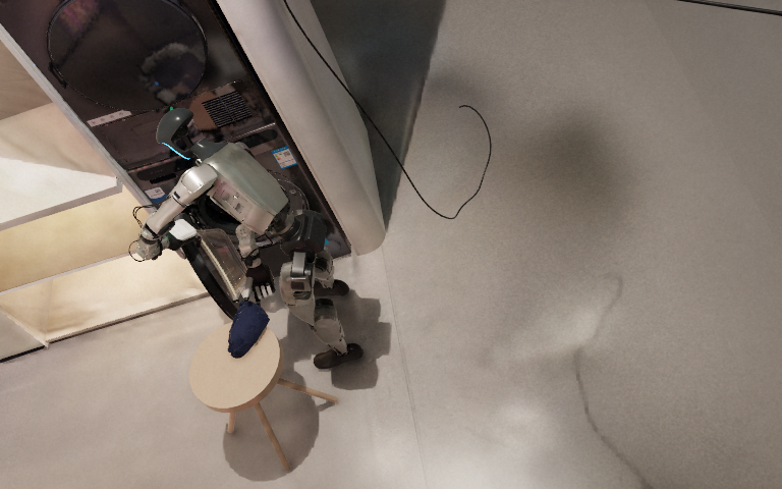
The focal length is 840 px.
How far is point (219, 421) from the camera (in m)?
3.33
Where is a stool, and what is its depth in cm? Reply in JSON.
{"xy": [226, 384], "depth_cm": 285.6}
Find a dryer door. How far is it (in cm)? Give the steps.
Position in the image: (103, 65)
Opposite edges: (48, 56), (208, 56)
Size in pixels = 208 - 48 = 160 px
True size ≈ 47.8 cm
Depth = focal length · true size / size in pixels = 840 · 47.8 / 160 = 250.9 cm
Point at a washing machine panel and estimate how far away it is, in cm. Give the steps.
Position in the image: (166, 170)
Opposite edges: (135, 182), (185, 167)
Size in pixels = √((185 - 135)² + (182 - 167)²) = 52 px
True size ≈ 20.3 cm
Depth = focal length · true size / size in pixels = 840 · 20.3 / 52 = 327.9 cm
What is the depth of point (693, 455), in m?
2.75
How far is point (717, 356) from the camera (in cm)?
291.6
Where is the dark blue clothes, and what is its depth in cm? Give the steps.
Position in the image: (244, 328)
Opposite edges: (232, 356), (257, 305)
Size in pixels = √((257 - 232)² + (356 - 305)²) = 57 px
True size ≈ 20.2 cm
Depth = focal length · true size / size in pixels = 840 · 20.2 / 57 = 297.7 cm
